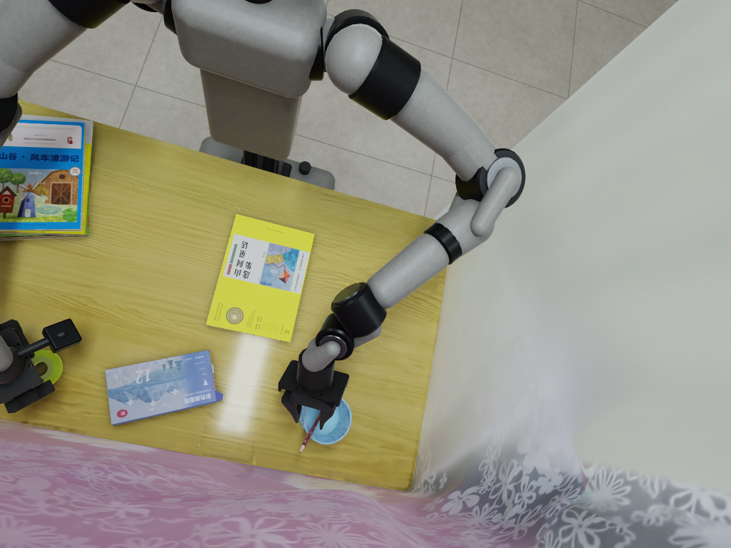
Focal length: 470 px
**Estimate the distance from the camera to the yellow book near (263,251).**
99.8 centimetres

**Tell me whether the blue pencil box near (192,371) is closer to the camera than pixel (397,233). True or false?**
True

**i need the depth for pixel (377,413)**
99.1 centimetres

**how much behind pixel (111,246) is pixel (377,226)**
14.3 centimetres

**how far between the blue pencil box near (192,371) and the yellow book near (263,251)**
27.7 centimetres

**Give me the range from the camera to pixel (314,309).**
100.7 centimetres

